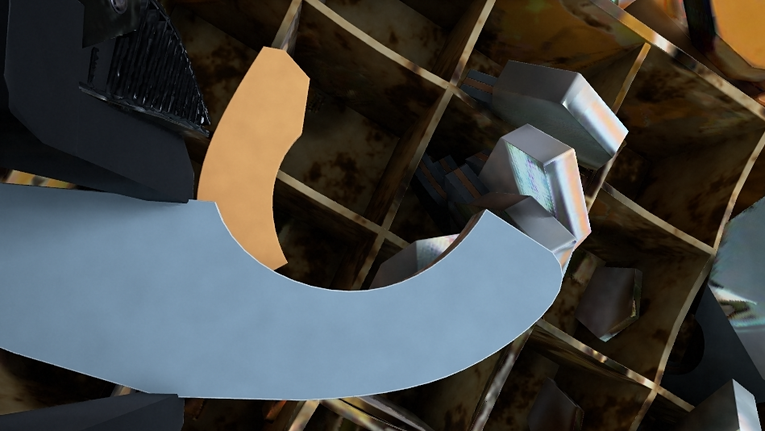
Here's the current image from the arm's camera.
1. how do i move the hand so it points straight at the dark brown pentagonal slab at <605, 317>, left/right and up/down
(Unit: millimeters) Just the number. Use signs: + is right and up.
+138, -8
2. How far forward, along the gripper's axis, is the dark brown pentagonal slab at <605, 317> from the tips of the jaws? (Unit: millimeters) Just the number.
227
